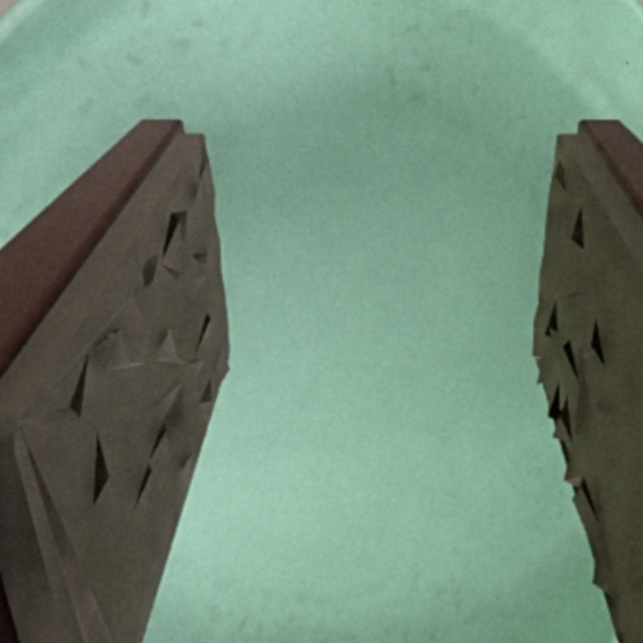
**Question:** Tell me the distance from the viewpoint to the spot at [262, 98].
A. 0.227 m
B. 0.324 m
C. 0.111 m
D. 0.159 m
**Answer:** D. 0.159 m

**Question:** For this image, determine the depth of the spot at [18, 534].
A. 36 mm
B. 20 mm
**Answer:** A. 36 mm

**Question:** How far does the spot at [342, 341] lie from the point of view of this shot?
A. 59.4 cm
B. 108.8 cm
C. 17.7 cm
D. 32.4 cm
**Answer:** C. 17.7 cm

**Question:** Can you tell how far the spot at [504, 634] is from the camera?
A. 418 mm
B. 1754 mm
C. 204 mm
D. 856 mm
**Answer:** C. 204 mm

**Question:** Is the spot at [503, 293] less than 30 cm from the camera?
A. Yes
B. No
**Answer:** A. Yes

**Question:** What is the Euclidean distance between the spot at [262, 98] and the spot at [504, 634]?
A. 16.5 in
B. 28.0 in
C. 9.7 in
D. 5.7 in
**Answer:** D. 5.7 in

